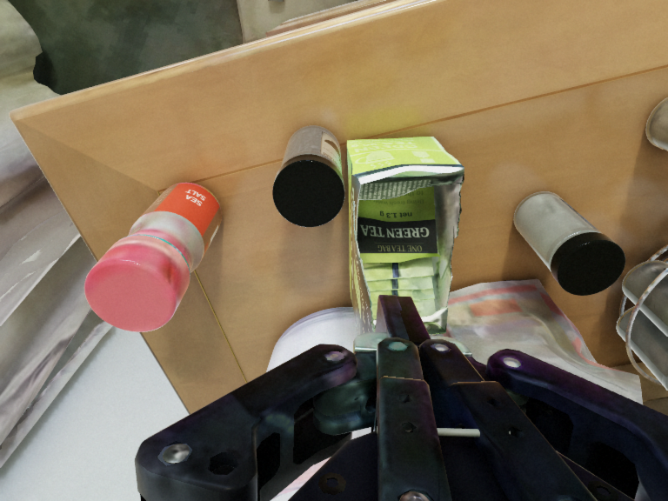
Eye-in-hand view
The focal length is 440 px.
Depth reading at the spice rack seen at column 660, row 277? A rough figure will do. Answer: Close to 36 cm.
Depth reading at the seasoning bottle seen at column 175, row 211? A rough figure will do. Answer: Close to 31 cm.
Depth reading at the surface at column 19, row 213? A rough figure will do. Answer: Close to 87 cm.
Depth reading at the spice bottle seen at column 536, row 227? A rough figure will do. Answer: Close to 34 cm.
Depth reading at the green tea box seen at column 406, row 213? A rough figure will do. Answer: Close to 34 cm.
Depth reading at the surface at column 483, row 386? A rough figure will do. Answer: Close to 10 cm.
